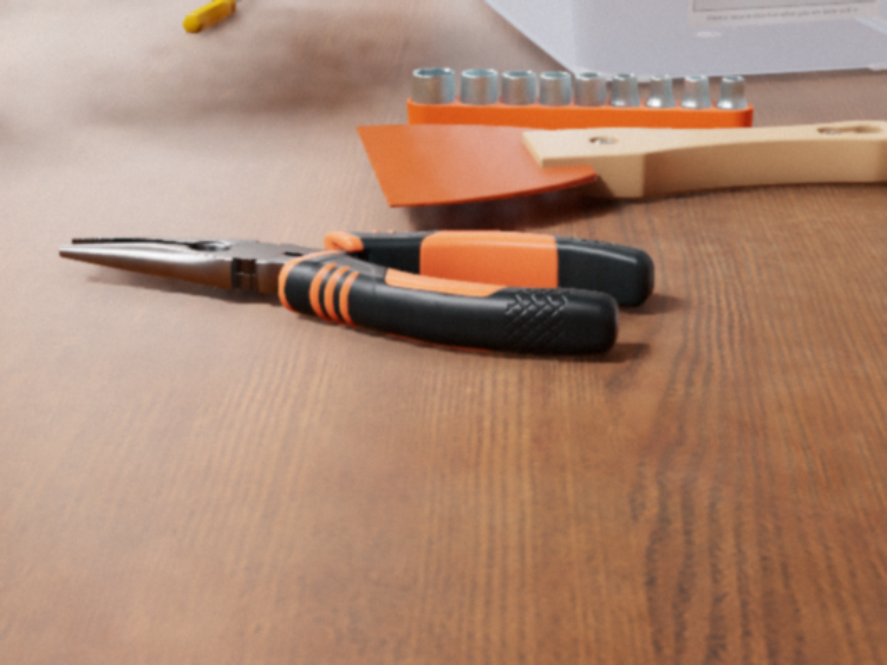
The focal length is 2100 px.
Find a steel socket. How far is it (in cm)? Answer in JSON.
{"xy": [430, 93], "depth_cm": 75.4}
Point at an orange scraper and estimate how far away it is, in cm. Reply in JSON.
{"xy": [596, 154], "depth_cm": 66.2}
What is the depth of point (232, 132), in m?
0.768
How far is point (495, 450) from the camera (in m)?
0.475
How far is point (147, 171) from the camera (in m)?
0.716
